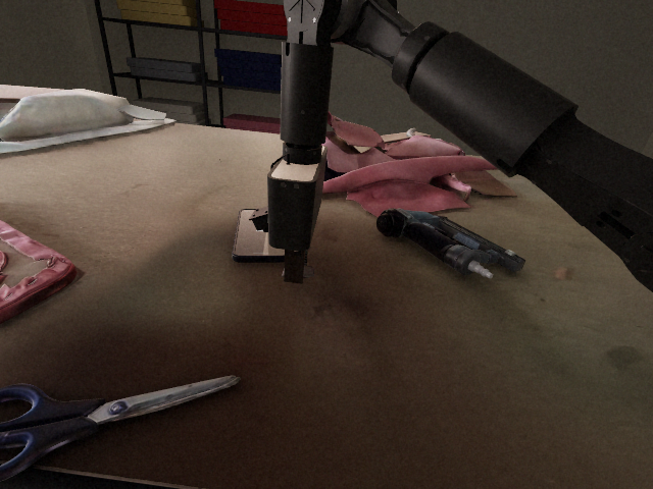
point column 545, row 391 depth (from camera)	341 mm
proximity winner point column 4, row 268 vs the pale folded material @ column 55, row 123	Point column 4, row 268
nearest pick (point column 109, row 342, the scissors @ column 41, row 431)	The scissors @ column 41, row 431
